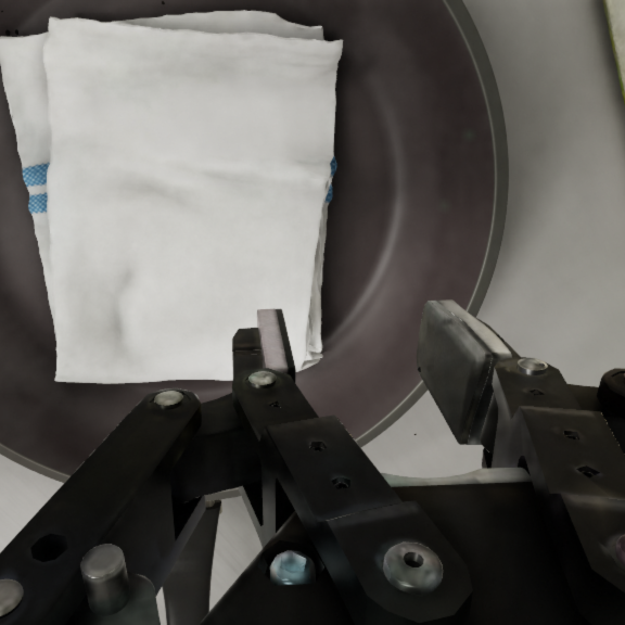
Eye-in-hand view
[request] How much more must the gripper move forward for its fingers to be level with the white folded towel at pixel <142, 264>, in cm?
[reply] 15.8
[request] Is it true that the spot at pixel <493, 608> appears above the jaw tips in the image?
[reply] no
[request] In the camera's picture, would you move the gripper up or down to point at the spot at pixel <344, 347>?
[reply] down
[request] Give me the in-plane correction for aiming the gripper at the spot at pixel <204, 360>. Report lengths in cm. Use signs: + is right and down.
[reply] -4.5, 8.3
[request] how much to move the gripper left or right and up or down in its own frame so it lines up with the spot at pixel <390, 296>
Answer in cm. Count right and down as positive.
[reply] 6.0, 5.3
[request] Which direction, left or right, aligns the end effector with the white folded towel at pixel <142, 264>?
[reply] left
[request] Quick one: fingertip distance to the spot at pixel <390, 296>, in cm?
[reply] 18.7
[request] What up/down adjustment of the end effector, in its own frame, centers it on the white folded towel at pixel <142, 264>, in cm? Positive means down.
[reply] 2.9
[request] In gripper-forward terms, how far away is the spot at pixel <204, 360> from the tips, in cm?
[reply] 15.2
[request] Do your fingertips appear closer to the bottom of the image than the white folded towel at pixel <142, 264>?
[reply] yes
